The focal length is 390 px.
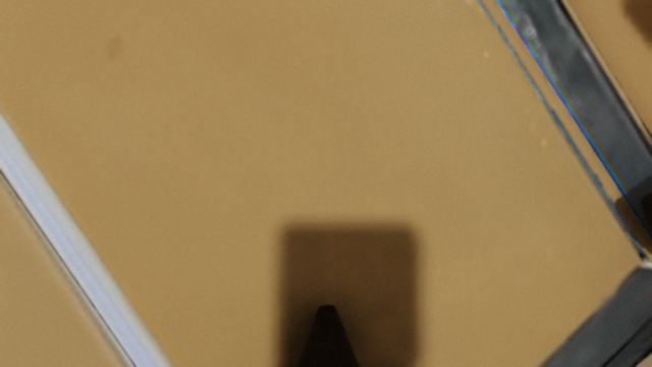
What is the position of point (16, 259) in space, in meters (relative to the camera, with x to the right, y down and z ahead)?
(-0.082, 0.020, 0.102)

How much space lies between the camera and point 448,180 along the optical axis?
12.9 centimetres

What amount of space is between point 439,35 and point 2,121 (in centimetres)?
13.5

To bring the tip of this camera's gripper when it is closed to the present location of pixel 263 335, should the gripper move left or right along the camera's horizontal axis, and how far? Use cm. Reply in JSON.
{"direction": "left", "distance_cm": 1.9}

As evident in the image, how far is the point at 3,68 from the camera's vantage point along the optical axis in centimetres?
10.5

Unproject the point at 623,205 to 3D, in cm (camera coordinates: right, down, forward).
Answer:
(11.0, 0.8, 14.2)

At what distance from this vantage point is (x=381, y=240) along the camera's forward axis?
4.82 inches

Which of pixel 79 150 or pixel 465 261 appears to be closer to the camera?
pixel 79 150

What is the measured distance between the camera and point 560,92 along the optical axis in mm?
140

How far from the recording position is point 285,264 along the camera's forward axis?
0.116m

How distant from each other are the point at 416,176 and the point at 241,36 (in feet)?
0.233

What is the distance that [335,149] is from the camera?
12.2 cm

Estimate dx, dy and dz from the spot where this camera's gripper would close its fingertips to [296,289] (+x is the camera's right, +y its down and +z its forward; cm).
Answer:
(-0.9, -0.8, 0.3)

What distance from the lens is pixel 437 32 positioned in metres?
0.133

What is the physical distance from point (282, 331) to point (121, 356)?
4.4 cm

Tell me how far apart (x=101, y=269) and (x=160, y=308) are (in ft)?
0.063

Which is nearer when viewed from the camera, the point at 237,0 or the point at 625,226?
the point at 237,0

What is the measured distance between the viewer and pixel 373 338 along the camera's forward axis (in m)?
0.119

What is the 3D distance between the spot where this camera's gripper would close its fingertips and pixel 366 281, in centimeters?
1.7

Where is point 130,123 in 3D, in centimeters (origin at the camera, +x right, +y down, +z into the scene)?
(-5.6, -1.7, 11.1)

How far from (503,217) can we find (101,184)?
0.414 ft

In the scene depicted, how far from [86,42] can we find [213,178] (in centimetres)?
5.3

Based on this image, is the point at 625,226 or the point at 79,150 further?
the point at 625,226

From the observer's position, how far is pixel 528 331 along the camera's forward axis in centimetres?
13.0
